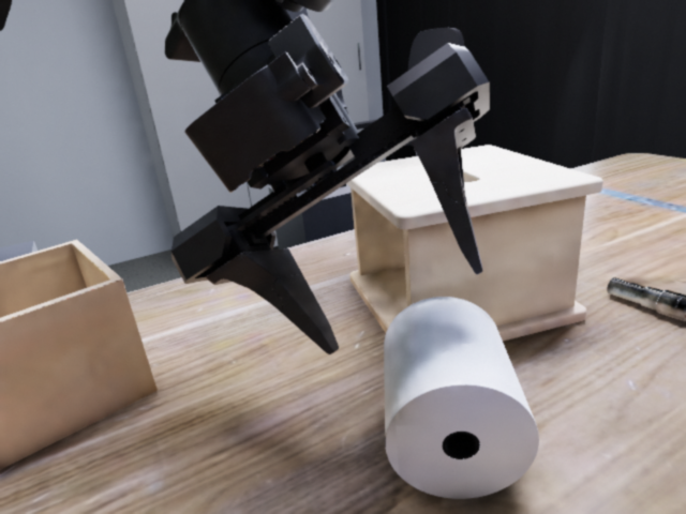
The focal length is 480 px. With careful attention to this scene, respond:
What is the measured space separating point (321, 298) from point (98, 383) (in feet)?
0.644

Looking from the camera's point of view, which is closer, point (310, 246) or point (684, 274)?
point (684, 274)

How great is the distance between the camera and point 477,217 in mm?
319

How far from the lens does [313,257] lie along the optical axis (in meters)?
0.532

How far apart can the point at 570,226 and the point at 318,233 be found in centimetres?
45.8

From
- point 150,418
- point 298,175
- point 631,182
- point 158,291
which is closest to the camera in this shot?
point 298,175

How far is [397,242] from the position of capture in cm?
45.4

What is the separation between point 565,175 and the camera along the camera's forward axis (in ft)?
1.126

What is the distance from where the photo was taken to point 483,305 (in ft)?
1.140

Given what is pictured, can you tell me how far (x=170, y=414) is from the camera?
31.7 centimetres

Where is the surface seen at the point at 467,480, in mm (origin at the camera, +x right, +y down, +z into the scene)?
(60, 108, 233)

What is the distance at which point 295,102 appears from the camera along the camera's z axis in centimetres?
19.0

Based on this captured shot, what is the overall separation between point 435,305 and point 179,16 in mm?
216

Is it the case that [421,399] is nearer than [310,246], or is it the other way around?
[421,399]

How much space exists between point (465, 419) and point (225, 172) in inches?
5.94

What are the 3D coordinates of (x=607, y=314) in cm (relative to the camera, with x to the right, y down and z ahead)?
(20.6, 4.5, 37.5)

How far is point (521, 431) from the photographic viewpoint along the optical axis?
21.8 cm

